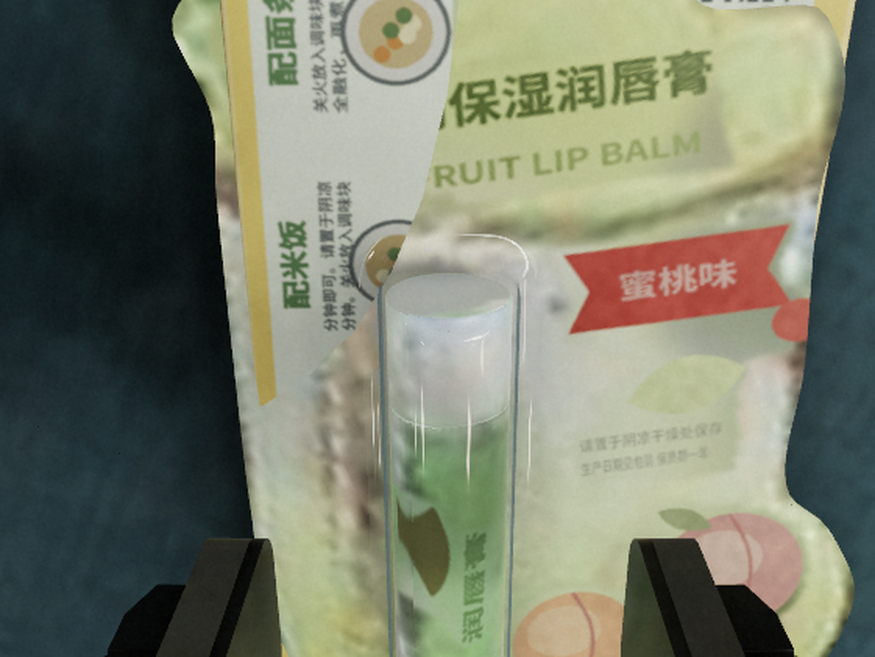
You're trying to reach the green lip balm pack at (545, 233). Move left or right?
It's right for the green lip balm pack at (545, 233).
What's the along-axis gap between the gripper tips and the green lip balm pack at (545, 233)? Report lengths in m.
About 0.033m along the axis.
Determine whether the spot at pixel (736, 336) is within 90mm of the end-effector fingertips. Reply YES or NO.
YES
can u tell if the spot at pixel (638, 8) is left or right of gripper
Right, that's it.
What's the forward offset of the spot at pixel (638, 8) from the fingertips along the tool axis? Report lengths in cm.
3.3cm along the approach axis.
